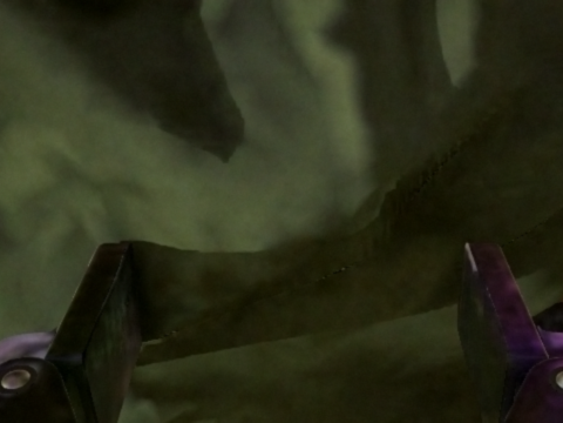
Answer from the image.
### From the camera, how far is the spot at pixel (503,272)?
0.129m

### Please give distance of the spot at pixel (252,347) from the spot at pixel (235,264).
0.048m

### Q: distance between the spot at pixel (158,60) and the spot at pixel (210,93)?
0.013m

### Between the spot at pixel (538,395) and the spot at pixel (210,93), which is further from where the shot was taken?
the spot at pixel (210,93)

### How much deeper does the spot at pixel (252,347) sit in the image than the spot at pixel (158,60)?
0.032m

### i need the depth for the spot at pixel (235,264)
0.141m

